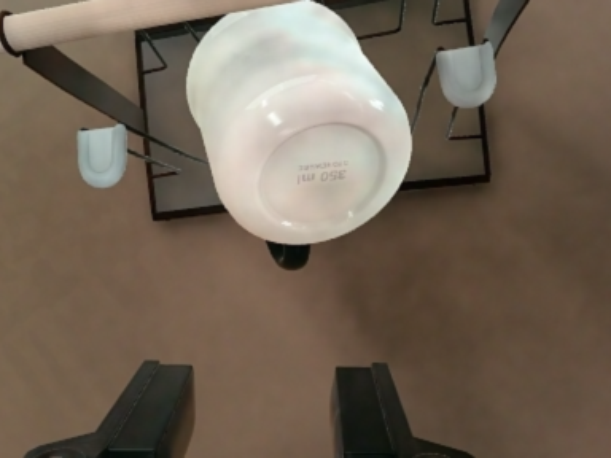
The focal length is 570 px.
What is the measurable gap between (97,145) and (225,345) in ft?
0.63

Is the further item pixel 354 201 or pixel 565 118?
pixel 565 118

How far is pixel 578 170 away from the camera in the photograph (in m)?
0.36

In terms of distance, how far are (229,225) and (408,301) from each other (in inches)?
5.15

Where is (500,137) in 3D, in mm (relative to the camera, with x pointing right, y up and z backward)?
(127, 60, -372)

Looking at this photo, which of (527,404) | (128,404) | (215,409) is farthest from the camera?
(215,409)

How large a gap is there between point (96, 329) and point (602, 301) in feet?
1.10

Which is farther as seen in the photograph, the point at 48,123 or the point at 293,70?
the point at 48,123

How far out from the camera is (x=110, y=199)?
1.320 ft

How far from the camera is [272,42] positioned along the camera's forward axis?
0.24m

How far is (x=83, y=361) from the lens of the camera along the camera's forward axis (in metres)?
0.40

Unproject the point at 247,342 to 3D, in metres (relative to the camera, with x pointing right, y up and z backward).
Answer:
(-0.039, -0.077, -0.383)

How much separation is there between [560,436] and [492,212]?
5.73 inches

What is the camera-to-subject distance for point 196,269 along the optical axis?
39.1cm

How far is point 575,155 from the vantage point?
36.5 cm

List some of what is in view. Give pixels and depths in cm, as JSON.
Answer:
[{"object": "white cup", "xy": [282, 126], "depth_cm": 21.8}]

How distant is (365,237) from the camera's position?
37.8cm

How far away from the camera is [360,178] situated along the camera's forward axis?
0.814 ft
